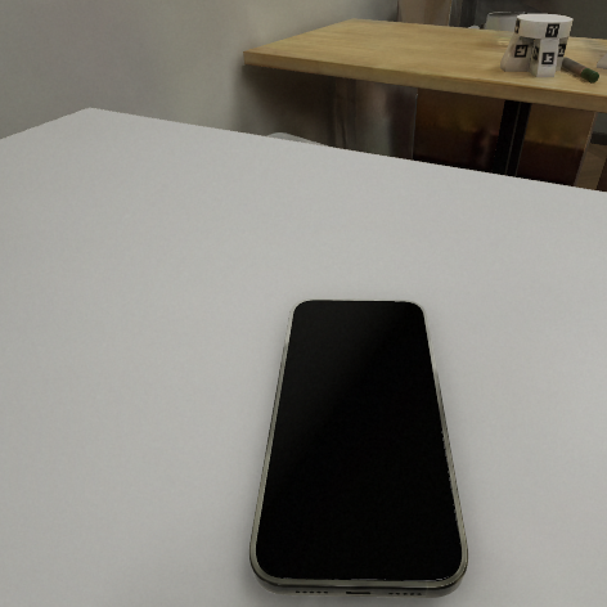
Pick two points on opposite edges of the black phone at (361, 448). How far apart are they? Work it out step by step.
True size ≈ 7.4 cm
Edges: (266, 448), (449, 448)
Size in the image = 449 - 266 = 183 px
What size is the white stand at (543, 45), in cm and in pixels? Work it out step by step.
True size ≈ 10.7 cm
Edges: (511, 37), (564, 51)
Size in the image = √((564 - 511)² + (51 - 37)²) = 55 px
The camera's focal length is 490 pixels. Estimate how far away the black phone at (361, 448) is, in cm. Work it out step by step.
Distance = focal length · true size / size in the image = 490 · 7.4 / 183 = 19.8 cm
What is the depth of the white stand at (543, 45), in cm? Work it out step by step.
Distance = focal length · true size / size in the image = 490 · 10.7 / 55 = 95.3 cm
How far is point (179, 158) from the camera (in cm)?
45.6
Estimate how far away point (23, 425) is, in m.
0.22
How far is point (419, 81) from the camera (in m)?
0.98
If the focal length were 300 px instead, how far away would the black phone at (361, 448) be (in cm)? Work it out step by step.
Distance = focal length · true size / size in the image = 300 · 7.4 / 183 = 12.1 cm
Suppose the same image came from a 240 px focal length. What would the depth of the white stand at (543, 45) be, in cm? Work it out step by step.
Distance = focal length · true size / size in the image = 240 · 10.7 / 55 = 46.7 cm
